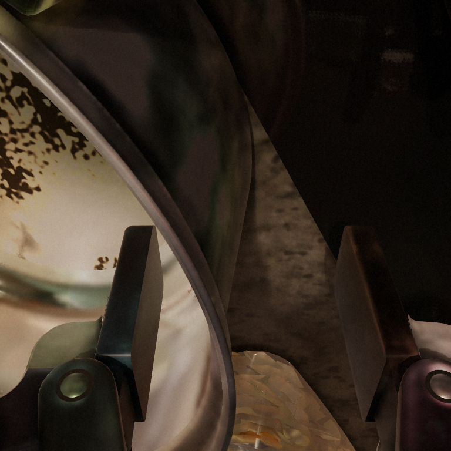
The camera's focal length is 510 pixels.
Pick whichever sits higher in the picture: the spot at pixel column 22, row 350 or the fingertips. the fingertips
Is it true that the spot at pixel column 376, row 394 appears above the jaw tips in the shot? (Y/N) N
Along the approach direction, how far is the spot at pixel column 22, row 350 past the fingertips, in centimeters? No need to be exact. 3 cm
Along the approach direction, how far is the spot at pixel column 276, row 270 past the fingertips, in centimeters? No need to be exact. 5 cm
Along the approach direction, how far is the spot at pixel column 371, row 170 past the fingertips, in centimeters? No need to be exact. 4 cm
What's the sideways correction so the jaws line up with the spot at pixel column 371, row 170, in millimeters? right by 40 mm
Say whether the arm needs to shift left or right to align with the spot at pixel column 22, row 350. left
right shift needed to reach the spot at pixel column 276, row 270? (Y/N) Y
